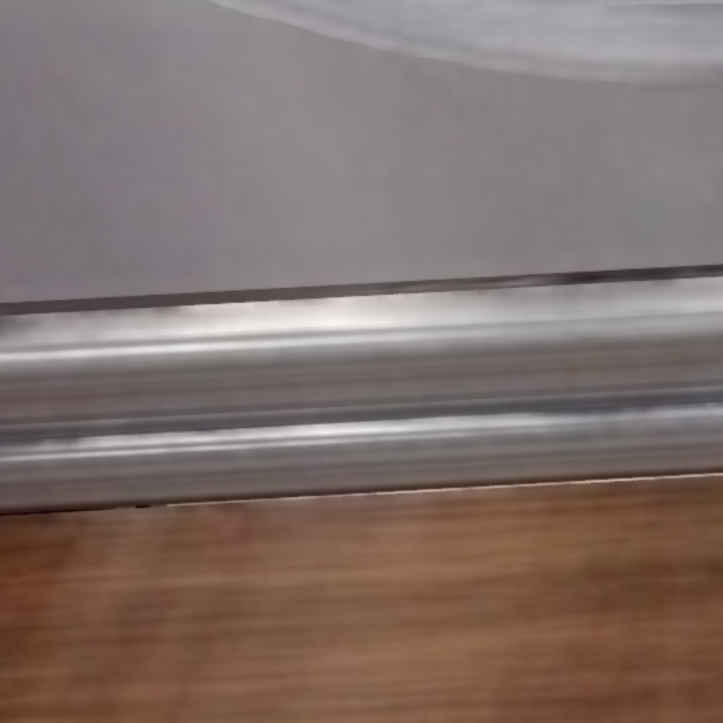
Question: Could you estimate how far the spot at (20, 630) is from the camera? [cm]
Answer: 22.0 cm from the camera.

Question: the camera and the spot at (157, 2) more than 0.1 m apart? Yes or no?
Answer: Yes.

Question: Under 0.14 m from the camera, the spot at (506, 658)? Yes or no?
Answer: No.

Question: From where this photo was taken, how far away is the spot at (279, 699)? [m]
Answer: It's about 0.208 m away.

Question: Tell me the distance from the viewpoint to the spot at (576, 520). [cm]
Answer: Looks like 22.1 cm.

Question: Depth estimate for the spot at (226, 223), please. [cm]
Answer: Approximately 19.5 cm.

